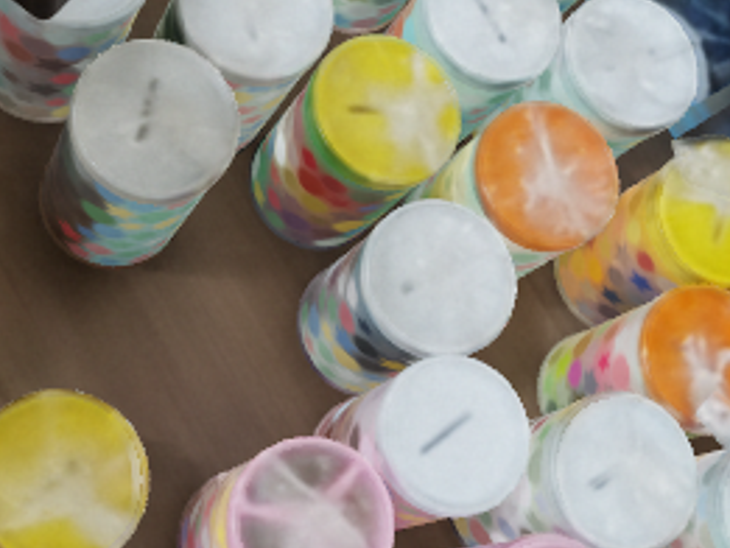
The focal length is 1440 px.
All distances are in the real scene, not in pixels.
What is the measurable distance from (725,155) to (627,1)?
0.076 m

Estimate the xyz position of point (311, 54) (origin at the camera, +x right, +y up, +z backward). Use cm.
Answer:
(-2.1, 8.4, -55.3)

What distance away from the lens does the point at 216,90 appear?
0.533 metres

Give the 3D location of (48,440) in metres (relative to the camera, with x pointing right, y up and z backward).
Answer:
(-0.108, -0.057, -0.490)

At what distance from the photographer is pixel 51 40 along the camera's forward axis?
535mm

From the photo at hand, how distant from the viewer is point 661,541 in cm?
54.4

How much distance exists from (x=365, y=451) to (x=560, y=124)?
15.4cm

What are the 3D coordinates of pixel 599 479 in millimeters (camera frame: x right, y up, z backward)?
(87, -76, -542)

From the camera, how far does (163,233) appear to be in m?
0.572

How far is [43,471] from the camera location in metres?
0.486

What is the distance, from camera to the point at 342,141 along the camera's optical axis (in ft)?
1.810

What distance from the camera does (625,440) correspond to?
550 mm

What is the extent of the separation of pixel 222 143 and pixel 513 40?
137 millimetres

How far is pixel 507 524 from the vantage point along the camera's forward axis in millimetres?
580

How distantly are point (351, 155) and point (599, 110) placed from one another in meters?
0.111

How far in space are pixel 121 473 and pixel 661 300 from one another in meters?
0.226

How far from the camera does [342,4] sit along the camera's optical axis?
648 mm
